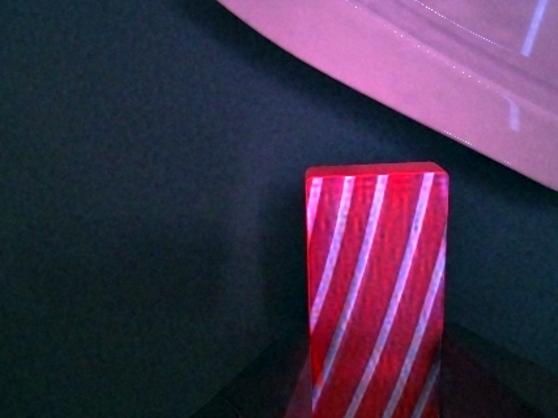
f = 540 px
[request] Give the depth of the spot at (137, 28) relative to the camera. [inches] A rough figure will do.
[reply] It's about 4 in away.
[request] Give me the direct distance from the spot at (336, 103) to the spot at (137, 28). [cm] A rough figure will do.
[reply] My estimate is 4 cm.
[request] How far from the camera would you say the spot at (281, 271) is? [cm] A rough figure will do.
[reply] The camera is 12 cm from the spot at (281, 271).
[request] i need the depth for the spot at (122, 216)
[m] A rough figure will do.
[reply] Depth: 0.12 m.
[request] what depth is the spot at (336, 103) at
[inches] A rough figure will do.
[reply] It's 4 in away.
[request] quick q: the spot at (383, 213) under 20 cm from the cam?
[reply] yes
